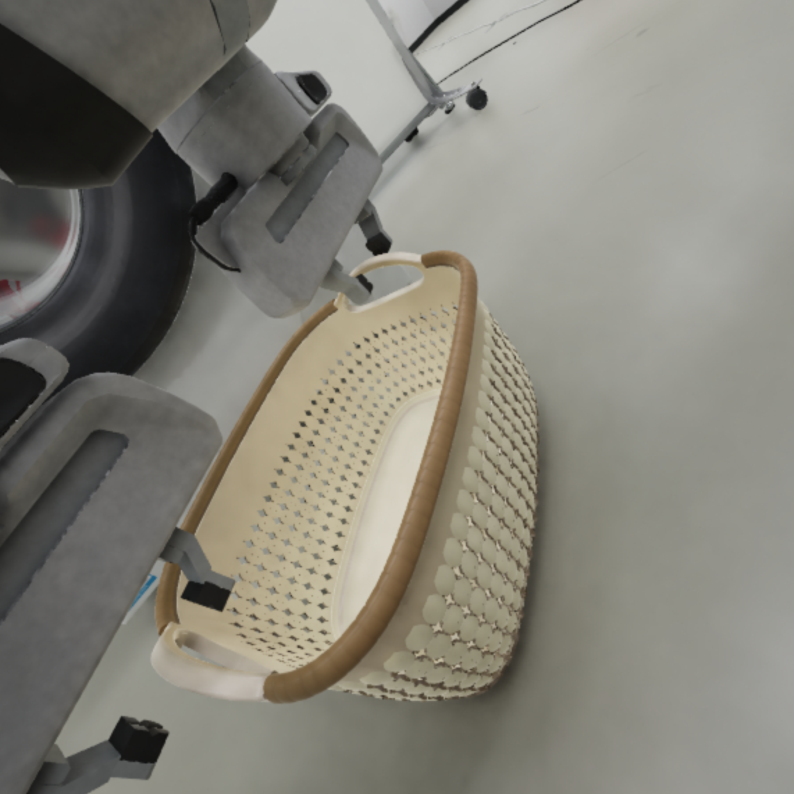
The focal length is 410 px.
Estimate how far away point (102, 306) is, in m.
0.412
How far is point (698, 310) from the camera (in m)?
0.323
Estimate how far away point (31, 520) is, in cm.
15.9
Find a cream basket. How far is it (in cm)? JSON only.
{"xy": [445, 638], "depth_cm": 19.7}
